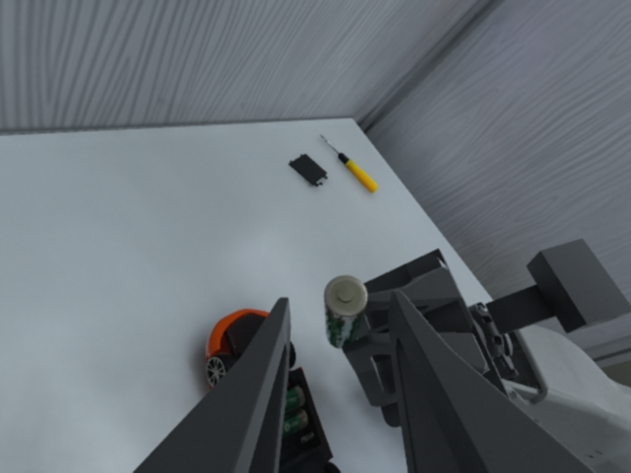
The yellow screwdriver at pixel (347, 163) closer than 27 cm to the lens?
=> no
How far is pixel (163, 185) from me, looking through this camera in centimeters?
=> Pixel (163, 185) sits 33.9 cm from the camera.
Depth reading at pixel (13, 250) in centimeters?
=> The camera depth at pixel (13, 250) is 23.4 cm.
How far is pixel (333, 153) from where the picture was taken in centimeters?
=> Along the camera's viewing axis, pixel (333, 153) is 60.9 cm out.
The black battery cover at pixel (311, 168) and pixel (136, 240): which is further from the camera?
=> Ranking the black battery cover at pixel (311, 168) and pixel (136, 240) by depth, the farther comes out as the black battery cover at pixel (311, 168).
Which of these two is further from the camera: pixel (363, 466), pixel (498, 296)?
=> Of the two, pixel (363, 466) and pixel (498, 296), the farther is pixel (498, 296).
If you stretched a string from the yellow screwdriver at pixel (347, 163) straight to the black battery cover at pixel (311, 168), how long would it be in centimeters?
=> The 3D distance between the yellow screwdriver at pixel (347, 163) and the black battery cover at pixel (311, 168) comes to 9.8 cm.
